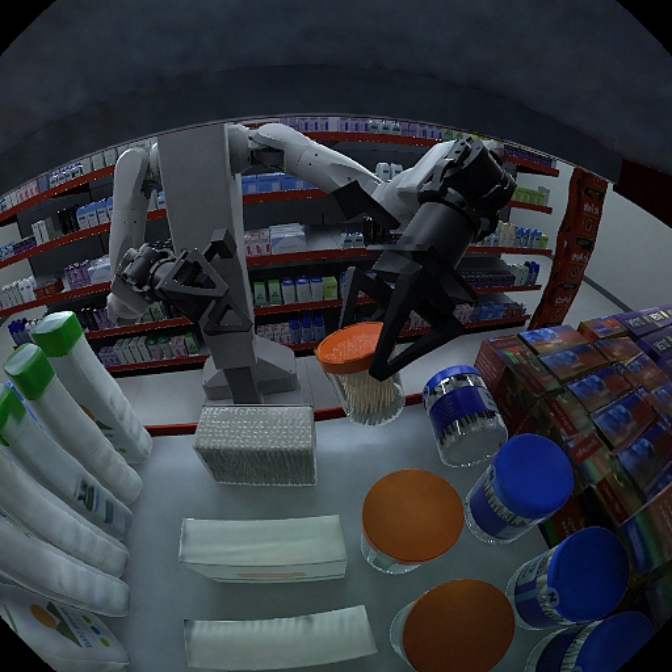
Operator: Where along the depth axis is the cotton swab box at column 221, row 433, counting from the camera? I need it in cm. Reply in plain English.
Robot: 22.4 centimeters.
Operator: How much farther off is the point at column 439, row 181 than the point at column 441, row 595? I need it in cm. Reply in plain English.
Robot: By about 10.8 centimeters.
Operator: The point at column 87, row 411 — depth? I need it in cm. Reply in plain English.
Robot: About 20.2 centimeters.
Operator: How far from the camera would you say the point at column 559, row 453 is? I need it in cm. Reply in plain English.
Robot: Somewhere near 17.8 centimeters.
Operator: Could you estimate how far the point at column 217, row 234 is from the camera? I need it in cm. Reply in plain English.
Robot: Estimated at 40.2 centimeters.
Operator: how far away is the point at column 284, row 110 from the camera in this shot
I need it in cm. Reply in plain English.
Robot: 13.6 centimeters, roughly.
